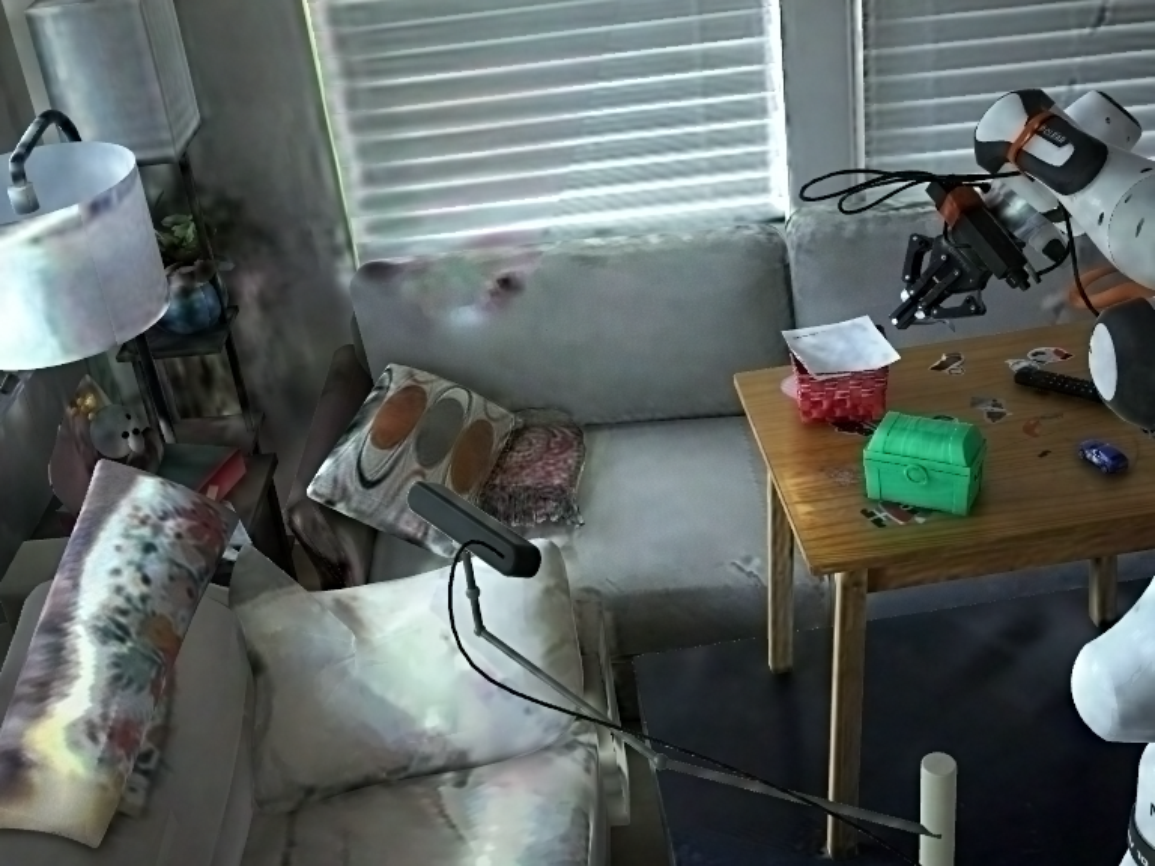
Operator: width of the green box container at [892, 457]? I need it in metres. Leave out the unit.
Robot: 0.15
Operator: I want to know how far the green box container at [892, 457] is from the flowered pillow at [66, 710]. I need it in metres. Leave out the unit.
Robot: 1.19
